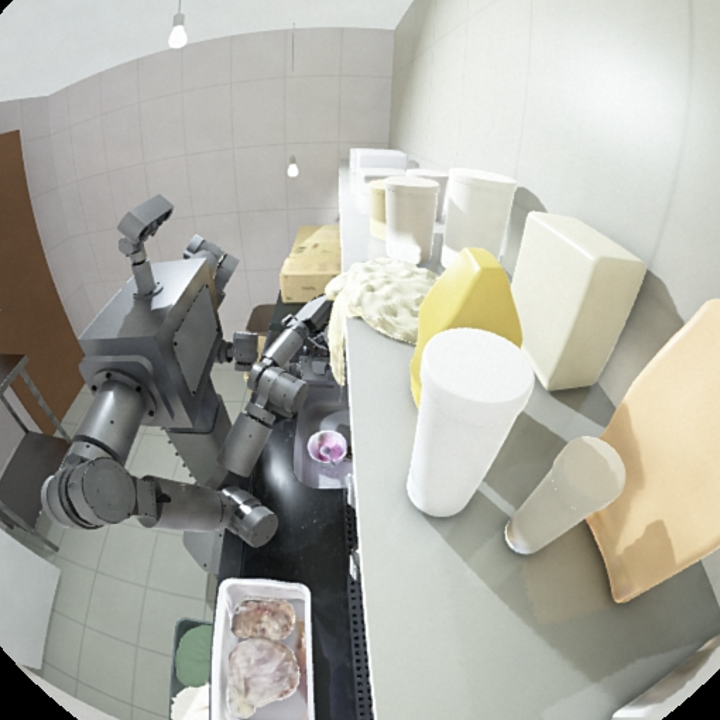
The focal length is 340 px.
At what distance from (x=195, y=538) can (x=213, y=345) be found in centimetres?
87.1

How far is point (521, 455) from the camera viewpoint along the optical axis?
0.884ft

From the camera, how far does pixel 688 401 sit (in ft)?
0.414

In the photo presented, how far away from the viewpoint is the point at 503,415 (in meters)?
0.149

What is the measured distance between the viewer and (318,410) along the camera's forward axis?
1.230 m

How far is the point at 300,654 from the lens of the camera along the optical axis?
1.587 feet

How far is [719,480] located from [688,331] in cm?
9.2

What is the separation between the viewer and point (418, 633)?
16.3 centimetres

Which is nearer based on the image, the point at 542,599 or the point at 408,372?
the point at 542,599

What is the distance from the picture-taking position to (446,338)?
7.16 inches

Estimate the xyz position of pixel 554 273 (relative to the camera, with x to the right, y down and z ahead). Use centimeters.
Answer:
(19.8, -8.5, 29.3)

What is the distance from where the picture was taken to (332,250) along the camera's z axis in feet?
5.266

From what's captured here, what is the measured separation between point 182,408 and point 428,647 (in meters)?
0.560

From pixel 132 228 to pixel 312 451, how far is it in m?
0.844

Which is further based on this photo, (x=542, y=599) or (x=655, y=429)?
(x=542, y=599)

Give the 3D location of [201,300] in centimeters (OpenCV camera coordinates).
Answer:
(-34.5, -12.4, 66.3)

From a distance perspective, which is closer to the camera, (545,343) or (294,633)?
(545,343)
